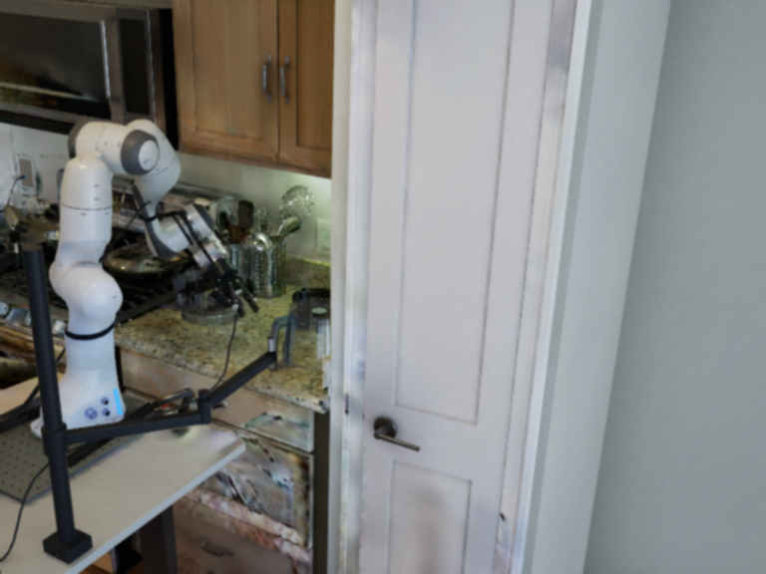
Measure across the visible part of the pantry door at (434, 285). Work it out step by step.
Physical size ≈ 36.4 cm
Opposite edges: (368, 283), (523, 289)
Size in pixels = √((523 - 368)² + (289 - 283)²) = 155 px
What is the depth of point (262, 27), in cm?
225.2
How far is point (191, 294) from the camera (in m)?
2.25
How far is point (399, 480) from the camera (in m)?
2.07
